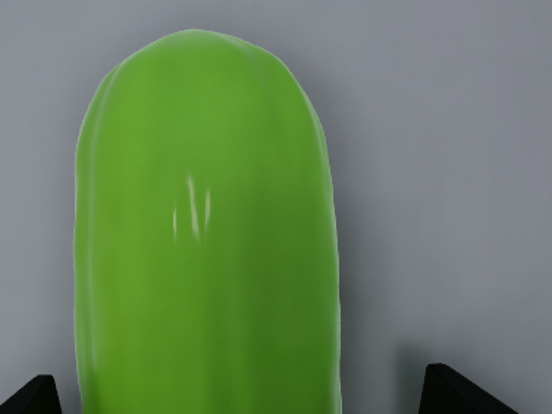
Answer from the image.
Say how far the surface at <179, 198> is from the green elongated vegetable at <237, 168>. -> 1 centimetre.
Estimate the camera's range to the green elongated vegetable at <237, 168>. -> 9 centimetres.
How far is the surface at <267, 144> from me, looking through this camera? -> 9 centimetres.
